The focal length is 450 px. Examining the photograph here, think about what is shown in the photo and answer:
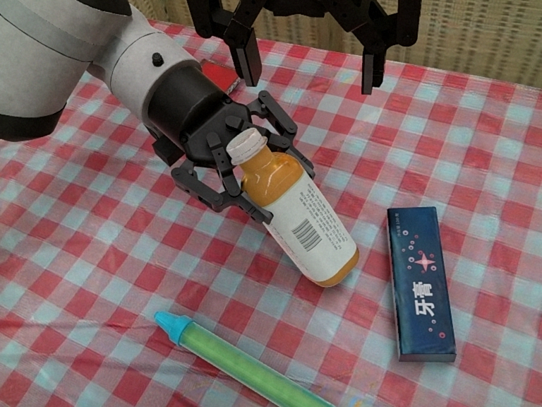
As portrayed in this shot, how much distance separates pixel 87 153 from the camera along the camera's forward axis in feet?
2.214

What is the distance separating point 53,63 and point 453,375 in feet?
1.555

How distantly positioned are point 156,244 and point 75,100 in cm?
33.6

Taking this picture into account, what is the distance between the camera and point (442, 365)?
449 mm

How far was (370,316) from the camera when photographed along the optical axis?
48.6cm

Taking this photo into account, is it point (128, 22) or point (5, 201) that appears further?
point (5, 201)

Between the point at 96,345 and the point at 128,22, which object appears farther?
the point at 96,345

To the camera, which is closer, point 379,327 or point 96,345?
point 379,327

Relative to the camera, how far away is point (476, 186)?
1.811ft

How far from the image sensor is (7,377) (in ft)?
1.660

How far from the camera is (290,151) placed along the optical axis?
45.5 cm

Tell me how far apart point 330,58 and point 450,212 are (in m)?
0.321

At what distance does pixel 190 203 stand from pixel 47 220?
7.94 inches

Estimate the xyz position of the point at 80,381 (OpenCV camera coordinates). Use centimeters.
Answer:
(-20.6, 19.3, 49.0)

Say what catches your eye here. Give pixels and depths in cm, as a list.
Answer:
- dark blue box (433, 344): 42.6 cm
- orange juice drink bottle (279, 193): 42.6 cm
- green water gun (253, 372): 44.3 cm

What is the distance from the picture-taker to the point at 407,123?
0.622 m

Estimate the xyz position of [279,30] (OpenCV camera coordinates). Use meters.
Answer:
(0.021, -0.417, 1.092)

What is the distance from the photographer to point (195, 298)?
525 mm
